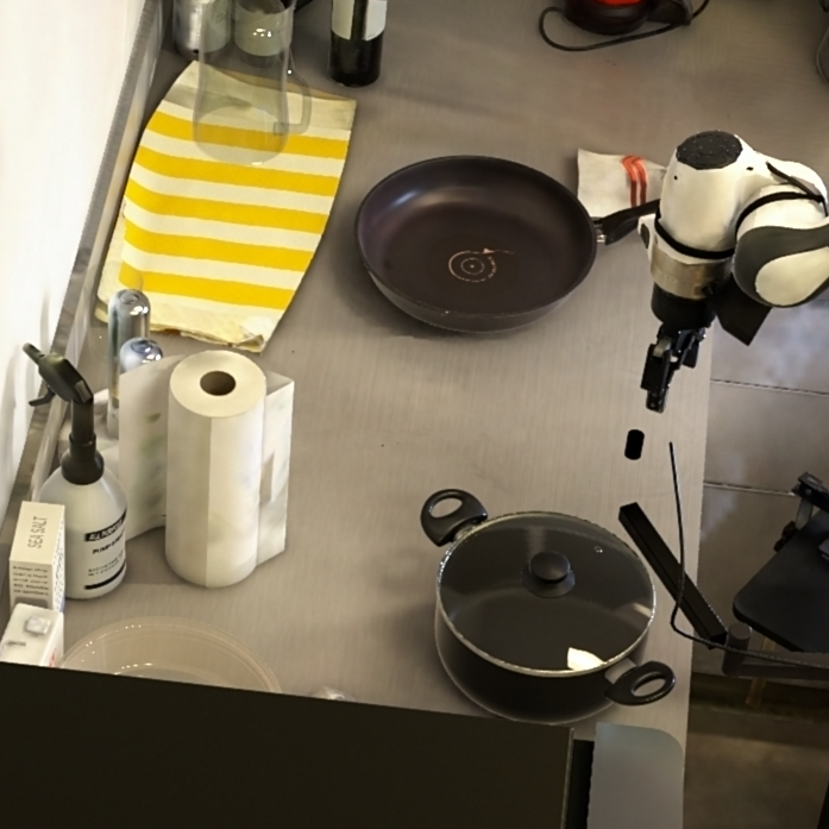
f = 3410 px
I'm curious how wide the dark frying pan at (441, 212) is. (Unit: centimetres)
31 centimeters
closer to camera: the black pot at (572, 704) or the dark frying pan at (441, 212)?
The black pot
